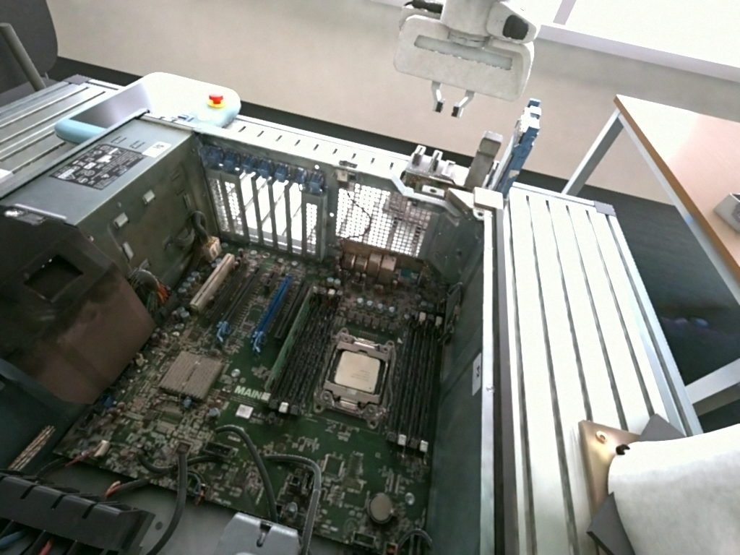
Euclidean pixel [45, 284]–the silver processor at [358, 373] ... 27 centimeters
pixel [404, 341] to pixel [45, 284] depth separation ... 16 centimeters
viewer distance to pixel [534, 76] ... 208 centimeters
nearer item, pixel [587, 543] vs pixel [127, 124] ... pixel [587, 543]
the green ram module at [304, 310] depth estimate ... 40 centimeters
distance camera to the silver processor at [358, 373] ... 37 centimeters
